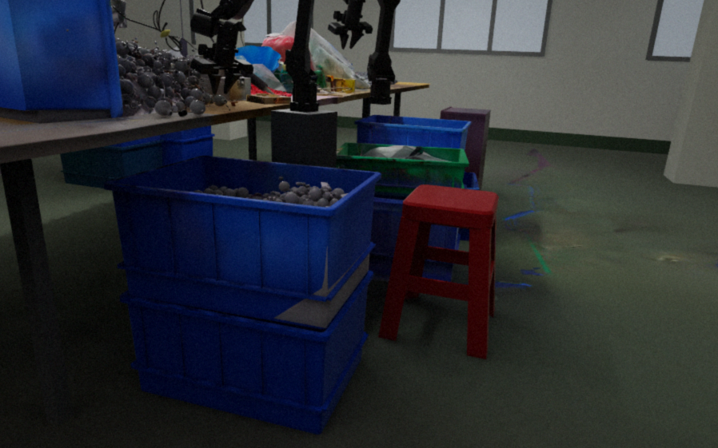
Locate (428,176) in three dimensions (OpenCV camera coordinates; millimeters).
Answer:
(283, -191, 2049)

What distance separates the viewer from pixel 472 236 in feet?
4.961

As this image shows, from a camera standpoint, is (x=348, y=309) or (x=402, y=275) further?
(x=402, y=275)

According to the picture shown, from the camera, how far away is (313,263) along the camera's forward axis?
1095mm

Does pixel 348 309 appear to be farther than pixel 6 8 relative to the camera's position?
Yes

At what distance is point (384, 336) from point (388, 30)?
105.9cm

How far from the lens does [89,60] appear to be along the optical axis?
107.7cm

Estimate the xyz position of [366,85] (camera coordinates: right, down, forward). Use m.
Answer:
(0.041, -0.744, 2.730)

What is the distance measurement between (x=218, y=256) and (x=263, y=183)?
389mm

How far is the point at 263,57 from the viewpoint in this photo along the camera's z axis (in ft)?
7.256

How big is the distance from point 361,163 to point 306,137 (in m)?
0.648

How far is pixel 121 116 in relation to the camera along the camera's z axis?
1.174 m

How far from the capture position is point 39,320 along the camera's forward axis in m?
1.134

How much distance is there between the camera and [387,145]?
93.06 inches

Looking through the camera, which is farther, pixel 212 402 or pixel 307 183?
pixel 307 183

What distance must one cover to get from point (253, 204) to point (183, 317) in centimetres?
37.2

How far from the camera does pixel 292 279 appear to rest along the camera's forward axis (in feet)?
3.682
